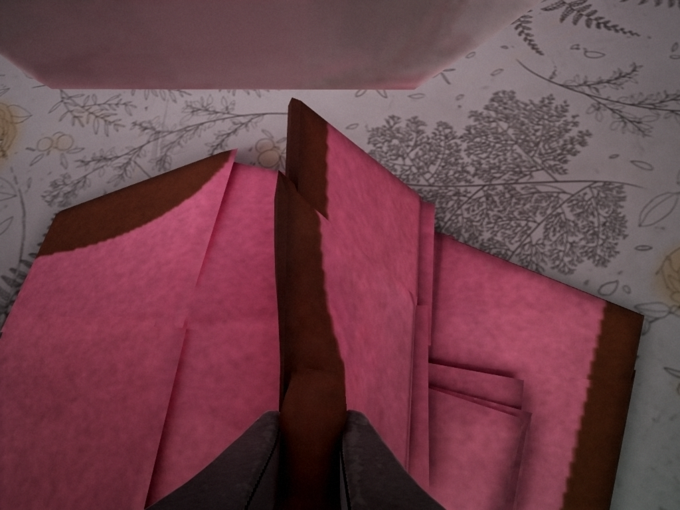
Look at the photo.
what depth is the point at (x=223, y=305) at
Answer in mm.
195 mm
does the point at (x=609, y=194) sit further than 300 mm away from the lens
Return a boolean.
False
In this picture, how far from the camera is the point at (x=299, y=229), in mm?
131 mm
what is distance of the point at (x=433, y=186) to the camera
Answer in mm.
243 mm
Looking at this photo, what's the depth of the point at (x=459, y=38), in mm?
22 mm
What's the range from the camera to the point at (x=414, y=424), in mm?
169 mm
